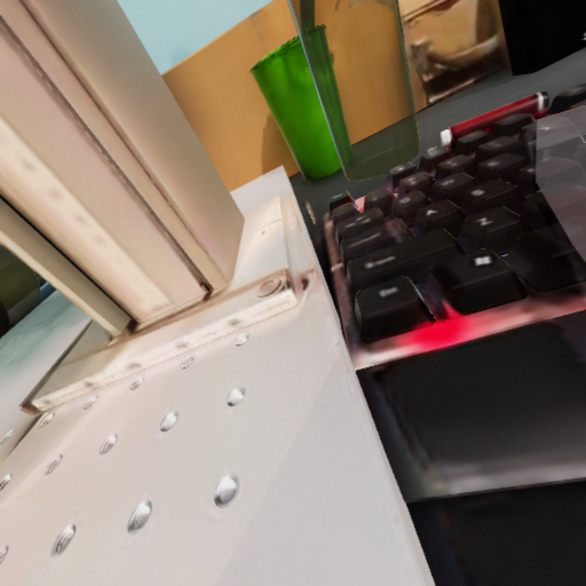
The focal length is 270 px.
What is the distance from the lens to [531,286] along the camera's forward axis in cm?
7.5

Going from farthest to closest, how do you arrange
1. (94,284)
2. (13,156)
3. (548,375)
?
(94,284) → (13,156) → (548,375)

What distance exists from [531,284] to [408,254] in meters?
0.034

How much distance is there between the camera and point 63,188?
10.1cm

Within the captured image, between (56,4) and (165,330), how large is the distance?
113mm

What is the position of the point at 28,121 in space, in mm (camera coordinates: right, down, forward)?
(-87, -56, 89)

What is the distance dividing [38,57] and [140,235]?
5.7 centimetres

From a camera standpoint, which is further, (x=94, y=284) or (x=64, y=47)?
(x=94, y=284)

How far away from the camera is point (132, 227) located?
111mm

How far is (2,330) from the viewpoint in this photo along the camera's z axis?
34.8 centimetres

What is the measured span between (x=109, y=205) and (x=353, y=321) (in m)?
0.103

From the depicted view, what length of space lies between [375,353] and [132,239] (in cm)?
10.6

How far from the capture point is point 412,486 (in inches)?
2.39

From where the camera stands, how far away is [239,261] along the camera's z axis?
0.469 ft

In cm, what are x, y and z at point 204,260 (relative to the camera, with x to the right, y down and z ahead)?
(-4.0, -1.5, 12.2)

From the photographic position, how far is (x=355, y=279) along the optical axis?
97 millimetres

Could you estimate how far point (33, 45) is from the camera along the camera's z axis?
79 millimetres

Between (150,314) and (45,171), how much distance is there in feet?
0.226

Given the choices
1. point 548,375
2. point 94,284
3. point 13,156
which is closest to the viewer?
point 548,375

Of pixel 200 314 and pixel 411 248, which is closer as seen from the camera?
pixel 411 248

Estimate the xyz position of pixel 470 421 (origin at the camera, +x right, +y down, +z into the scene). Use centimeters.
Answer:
(4.1, 2.9, 6.2)

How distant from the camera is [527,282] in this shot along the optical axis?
2.99 inches

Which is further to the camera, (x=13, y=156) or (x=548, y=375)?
(x=13, y=156)
